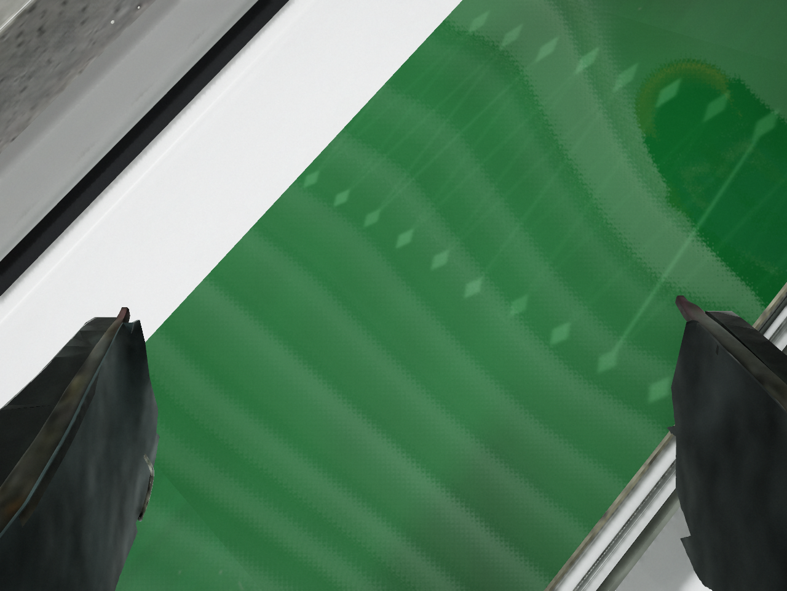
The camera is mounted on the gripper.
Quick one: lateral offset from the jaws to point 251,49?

Left 75 mm

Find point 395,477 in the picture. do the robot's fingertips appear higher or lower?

Higher

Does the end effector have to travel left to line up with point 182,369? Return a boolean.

True

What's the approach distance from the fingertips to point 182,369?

98 mm

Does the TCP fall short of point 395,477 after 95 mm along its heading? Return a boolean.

False

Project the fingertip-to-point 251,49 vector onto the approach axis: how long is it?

339 mm

